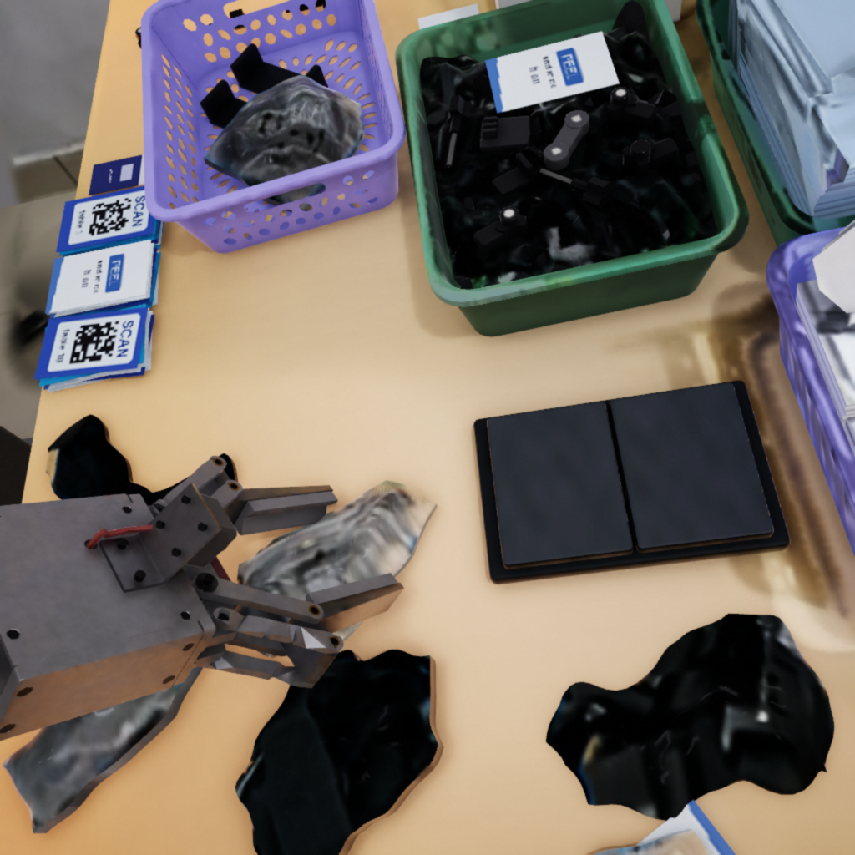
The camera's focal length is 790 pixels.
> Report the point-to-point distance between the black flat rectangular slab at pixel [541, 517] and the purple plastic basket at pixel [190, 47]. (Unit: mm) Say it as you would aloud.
Five hundred three millimetres.
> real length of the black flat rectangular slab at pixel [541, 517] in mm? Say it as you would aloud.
One hundred fifty-seven millimetres.
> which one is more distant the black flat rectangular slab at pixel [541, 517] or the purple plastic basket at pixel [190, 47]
The purple plastic basket.
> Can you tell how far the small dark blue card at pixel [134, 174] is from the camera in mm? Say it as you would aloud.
Six hundred forty-three millimetres.
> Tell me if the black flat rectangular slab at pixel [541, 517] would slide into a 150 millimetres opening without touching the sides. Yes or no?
Yes.
